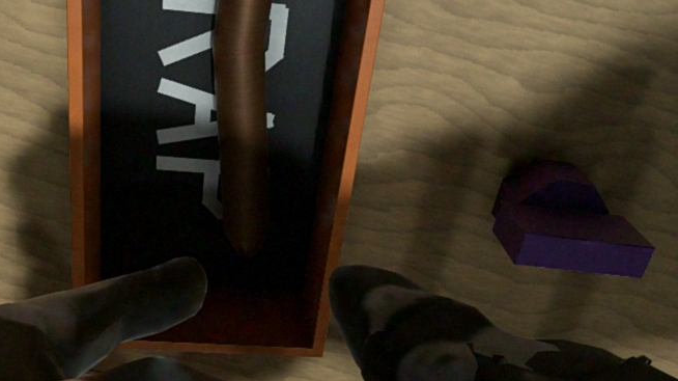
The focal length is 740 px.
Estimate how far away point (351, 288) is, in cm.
12.5
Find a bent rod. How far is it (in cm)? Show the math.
Position in the image: (236, 49)
Opposite edges: (217, 128), (267, 128)
Span in the image = 267 - 217 = 50 px
True span: about 1.2 cm
Distance from the camera = focal length * true span / span in the image = 740 * 1.2 / 50 = 17.8 cm
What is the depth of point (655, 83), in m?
0.193
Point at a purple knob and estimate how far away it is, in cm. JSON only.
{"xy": [529, 214], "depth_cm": 18.6}
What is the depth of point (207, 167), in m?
0.190
